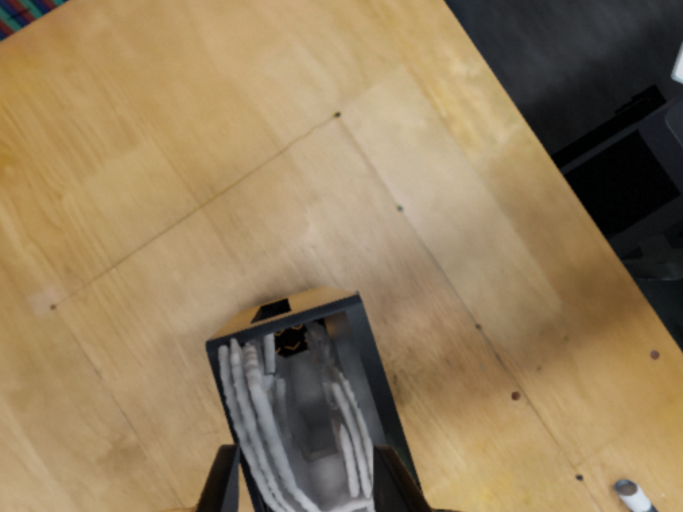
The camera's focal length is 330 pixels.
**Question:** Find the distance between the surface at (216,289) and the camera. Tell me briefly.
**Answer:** Close to 27.4 centimeters.

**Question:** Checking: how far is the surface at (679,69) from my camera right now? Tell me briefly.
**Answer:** 39.0 centimeters from the camera.

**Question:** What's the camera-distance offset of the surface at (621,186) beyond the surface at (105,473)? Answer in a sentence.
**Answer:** That's about 83.8 centimeters.

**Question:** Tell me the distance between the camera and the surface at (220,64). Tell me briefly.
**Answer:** 28.6 centimeters.

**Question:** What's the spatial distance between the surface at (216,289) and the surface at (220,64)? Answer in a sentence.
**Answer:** They're about 20.3 centimeters apart.

